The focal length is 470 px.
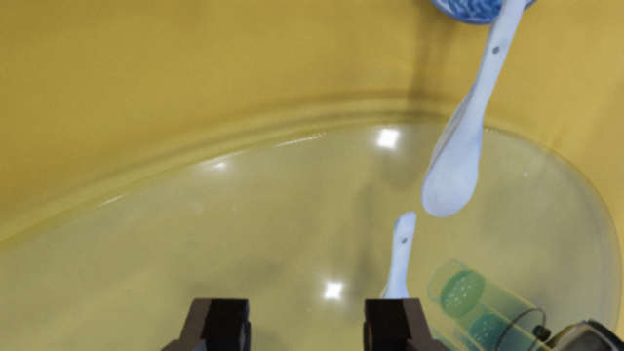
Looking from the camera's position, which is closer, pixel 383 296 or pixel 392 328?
pixel 392 328

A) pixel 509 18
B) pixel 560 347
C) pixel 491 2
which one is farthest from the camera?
pixel 560 347

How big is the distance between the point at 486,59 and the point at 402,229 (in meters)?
0.11

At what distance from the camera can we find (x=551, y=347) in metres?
0.47

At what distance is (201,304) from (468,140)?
215mm

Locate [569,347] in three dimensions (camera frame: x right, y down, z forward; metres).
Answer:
(0.253, 0.169, 0.463)

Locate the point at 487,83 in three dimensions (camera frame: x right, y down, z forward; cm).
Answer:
(9.7, -5.1, 26.2)

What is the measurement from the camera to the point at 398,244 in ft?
0.97

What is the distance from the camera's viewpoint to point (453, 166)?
0.30 metres

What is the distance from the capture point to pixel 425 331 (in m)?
0.12

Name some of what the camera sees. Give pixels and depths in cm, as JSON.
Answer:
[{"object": "green drinking glass", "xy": [466, 303], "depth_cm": 33.6}, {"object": "white spoon", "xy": [449, 174], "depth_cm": 30.6}]

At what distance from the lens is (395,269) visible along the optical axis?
0.31 meters

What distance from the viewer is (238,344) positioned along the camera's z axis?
0.11m

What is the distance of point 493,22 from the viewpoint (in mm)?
240

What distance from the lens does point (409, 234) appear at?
29.6cm

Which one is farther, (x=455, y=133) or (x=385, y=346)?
(x=455, y=133)
